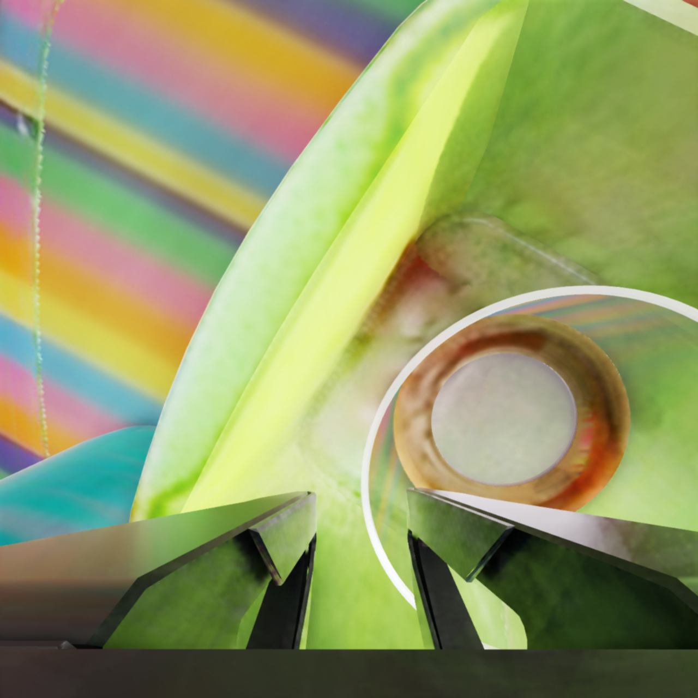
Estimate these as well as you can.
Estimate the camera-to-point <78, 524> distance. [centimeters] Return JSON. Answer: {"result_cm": 10.0}
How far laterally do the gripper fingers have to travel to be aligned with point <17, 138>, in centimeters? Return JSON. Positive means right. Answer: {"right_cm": -15.1}
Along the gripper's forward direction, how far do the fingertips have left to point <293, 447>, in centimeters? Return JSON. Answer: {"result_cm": 6.0}
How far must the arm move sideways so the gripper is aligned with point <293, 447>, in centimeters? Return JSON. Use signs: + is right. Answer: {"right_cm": -2.8}
